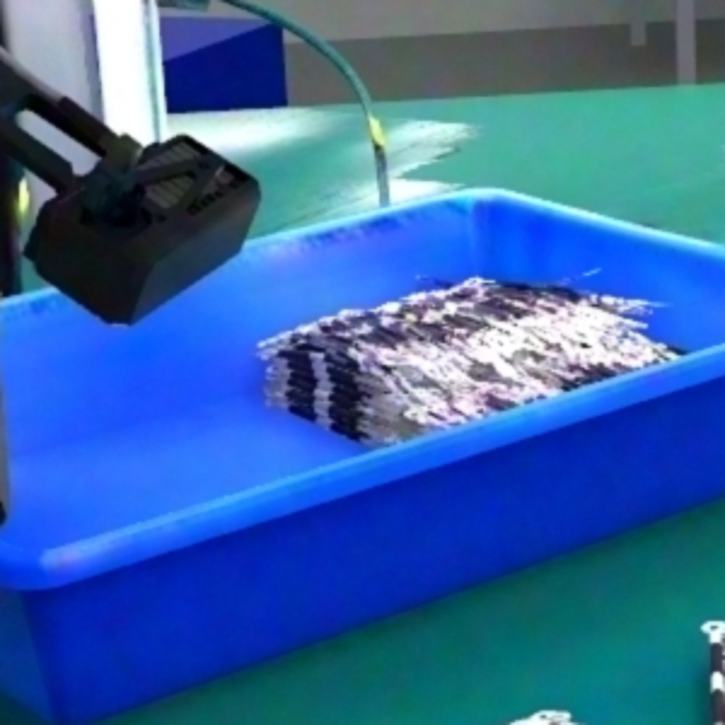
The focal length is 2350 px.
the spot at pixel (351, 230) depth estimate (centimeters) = 115.3
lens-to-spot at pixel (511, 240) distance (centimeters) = 118.6
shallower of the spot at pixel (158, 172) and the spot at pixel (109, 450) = spot at pixel (158, 172)
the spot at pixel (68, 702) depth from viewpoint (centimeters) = 79.5
